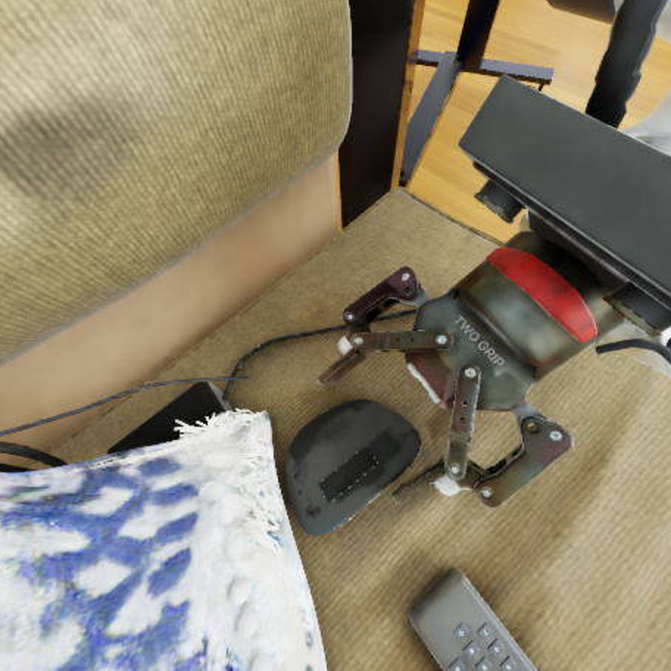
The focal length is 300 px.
Q: Given 20 inches, is the black cable at (55, 464) nearer the camera than that?
A: yes
Q: Is point (36, 3) at a shallower depth than point (533, 533)?
A: yes
Q: How much distance separates the camera from point (627, 448)? I need it in inches. Digits only.
A: 8.8
Q: Estimate how far from the lens point (377, 231) is. I need it in inches. Digits only.
A: 13.8
